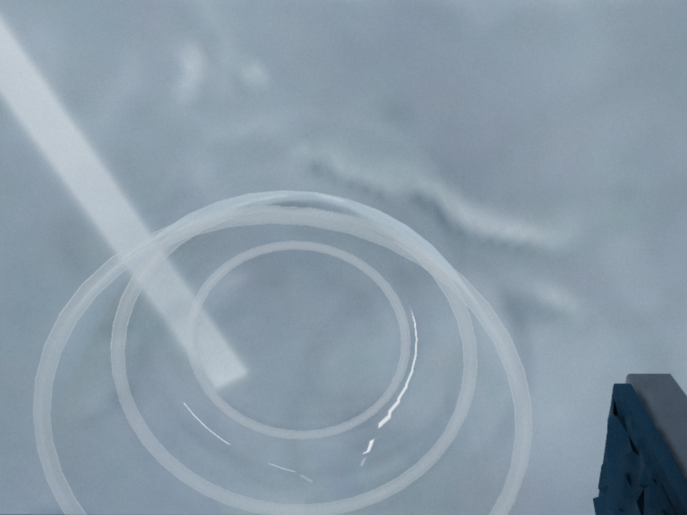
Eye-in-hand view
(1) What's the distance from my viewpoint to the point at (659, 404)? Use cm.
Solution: Approximately 9.9 cm
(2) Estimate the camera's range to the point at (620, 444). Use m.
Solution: Approximately 0.102 m
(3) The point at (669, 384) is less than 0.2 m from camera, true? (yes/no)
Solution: Yes
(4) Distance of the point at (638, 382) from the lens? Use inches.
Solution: Approximately 4.1 in
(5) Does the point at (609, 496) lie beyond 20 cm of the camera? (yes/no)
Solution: No
